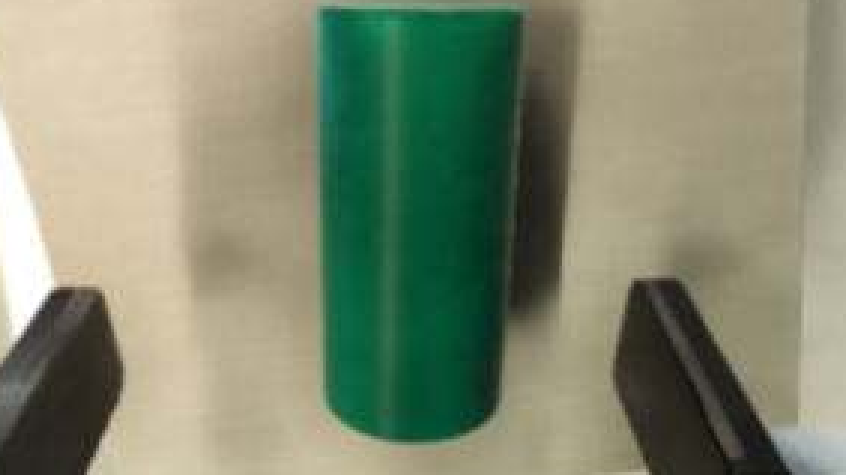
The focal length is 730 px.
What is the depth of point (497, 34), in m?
0.092
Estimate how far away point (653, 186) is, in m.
0.125
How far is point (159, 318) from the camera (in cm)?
13.3
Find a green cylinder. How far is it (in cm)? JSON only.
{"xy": [443, 144], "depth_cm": 9.3}
